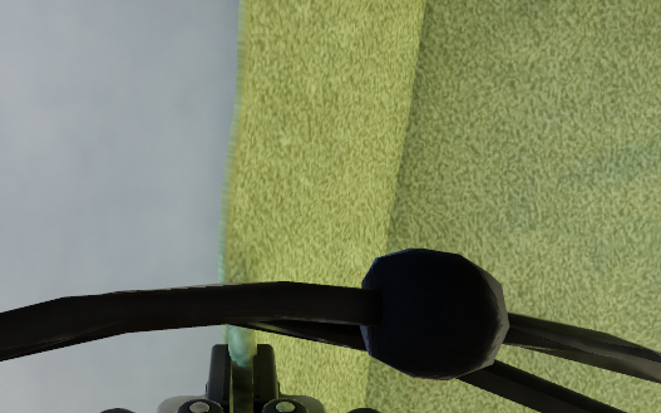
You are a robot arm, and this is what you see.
Checking: how far is the surface at (x=593, y=334) from my camera right now in m? Roughly is fine.
0.11 metres or so.
Out of the surface at (x=78, y=89) and the surface at (x=507, y=367), which one is the farther away?
The farther one is the surface at (x=78, y=89).
From the surface at (x=593, y=334), how far is the surface at (x=248, y=152) in m? Roughly is fine.
Looks like 0.12 metres.
Camera-to-surface at (x=265, y=119) range in m? Roughly is fine.
About 0.21 metres from the camera.
Let me know the depth of the surface at (x=285, y=206). Report lengths in m. Roughly is fine.
It's 0.23 metres away.
How far does the surface at (x=111, y=178) lie from the point of view of this shot in m? Roughly is fine.
Somewhere near 0.27 metres.
how far between the surface at (x=507, y=367) and the surface at (x=265, y=119)
Report lengths in m. Roughly is fine.
Estimated: 0.12 metres.
How far does the camera sit from the surface at (x=248, y=152) in m? Roughly is fine.
It's roughly 0.21 metres from the lens.
